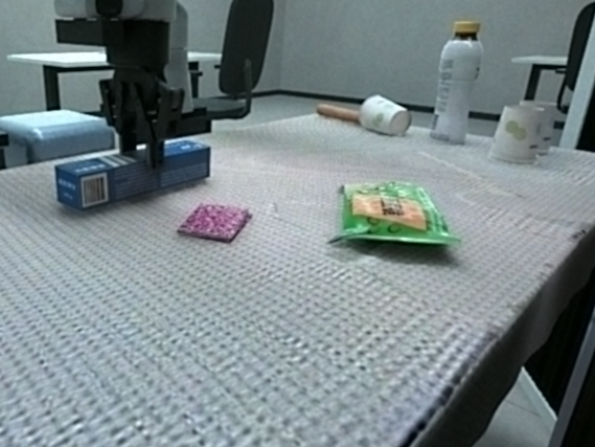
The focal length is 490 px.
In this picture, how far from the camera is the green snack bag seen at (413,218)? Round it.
52 centimeters
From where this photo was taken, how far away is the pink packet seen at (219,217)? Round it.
53 centimeters
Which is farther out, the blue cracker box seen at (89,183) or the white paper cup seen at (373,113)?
the white paper cup
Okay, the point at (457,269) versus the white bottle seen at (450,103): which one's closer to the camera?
the point at (457,269)
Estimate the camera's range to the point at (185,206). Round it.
56 centimeters
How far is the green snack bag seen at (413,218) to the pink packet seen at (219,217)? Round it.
20 centimeters
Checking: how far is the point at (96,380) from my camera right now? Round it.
28 centimeters
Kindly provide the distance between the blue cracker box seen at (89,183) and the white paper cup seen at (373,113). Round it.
70 centimeters
